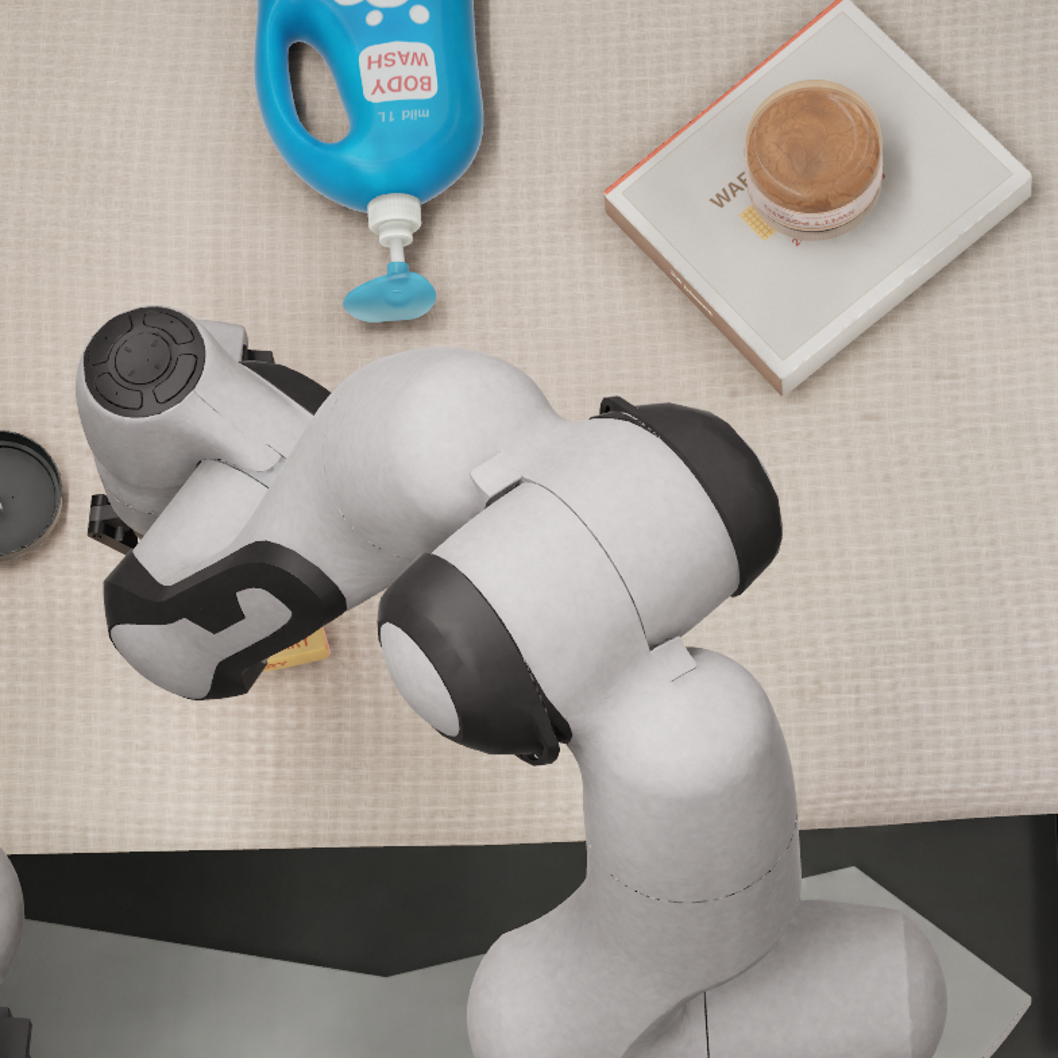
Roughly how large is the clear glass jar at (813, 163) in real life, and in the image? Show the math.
Actual size ≈ 9.1 cm
Opposite edges: (813, 79), (813, 230)
Apparent size = 230 - 79 = 151 px
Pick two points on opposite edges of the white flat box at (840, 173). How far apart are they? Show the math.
Actual size ≈ 20.7 cm
Opposite edges: (689, 298), (944, 89)
Apparent size = √((944 - 689)² + (298 - 89)²) = 330 px
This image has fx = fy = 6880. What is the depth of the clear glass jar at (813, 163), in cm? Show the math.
Distance = focal length × actual size / apparent size = 6880 × 9.1 / 151 = 414.6 cm
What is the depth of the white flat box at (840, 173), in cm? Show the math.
Distance = focal length × actual size / apparent size = 6880 × 20.7 / 330 = 431.6 cm
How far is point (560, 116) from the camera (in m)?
4.258
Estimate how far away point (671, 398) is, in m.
4.189
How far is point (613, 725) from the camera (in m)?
3.453
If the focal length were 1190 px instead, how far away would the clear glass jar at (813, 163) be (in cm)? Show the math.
Distance = focal length × actual size / apparent size = 1190 × 9.1 / 151 = 71.7 cm
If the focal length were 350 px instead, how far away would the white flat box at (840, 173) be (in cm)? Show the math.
Distance = focal length × actual size / apparent size = 350 × 20.7 / 330 = 22.0 cm
